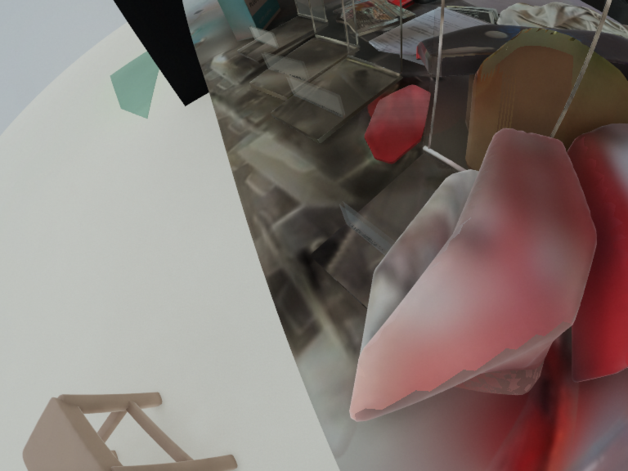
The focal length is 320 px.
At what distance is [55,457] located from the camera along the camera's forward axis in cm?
47.1

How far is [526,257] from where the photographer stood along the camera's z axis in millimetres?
76

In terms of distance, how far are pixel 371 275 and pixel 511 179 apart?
7.4 cm

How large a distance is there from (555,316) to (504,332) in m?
0.016

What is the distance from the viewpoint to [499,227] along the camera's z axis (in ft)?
0.271

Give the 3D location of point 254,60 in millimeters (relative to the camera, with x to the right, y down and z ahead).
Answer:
(-57, -168, 273)

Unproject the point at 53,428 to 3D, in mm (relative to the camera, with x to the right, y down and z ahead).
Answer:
(-652, 484, 512)

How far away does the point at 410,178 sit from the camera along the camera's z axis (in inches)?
6.29

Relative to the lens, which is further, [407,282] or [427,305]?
[407,282]

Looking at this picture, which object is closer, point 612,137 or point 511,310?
point 511,310

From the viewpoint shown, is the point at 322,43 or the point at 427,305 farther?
the point at 322,43

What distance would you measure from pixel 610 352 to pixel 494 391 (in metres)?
0.050

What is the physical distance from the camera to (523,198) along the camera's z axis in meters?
0.084

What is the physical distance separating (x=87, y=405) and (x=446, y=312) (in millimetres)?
963

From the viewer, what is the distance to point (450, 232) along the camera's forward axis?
119 mm

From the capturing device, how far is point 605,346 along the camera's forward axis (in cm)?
7.6

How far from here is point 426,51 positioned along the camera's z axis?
0.491ft

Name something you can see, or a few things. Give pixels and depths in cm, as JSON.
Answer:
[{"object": "red octagonal slab", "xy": [409, 109], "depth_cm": 18.7}, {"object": "stool", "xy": [74, 434], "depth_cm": 49.4}, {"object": "clear panel", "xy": [328, 114], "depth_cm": 20.1}, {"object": "pink white pack", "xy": [500, 309], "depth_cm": 7.2}]
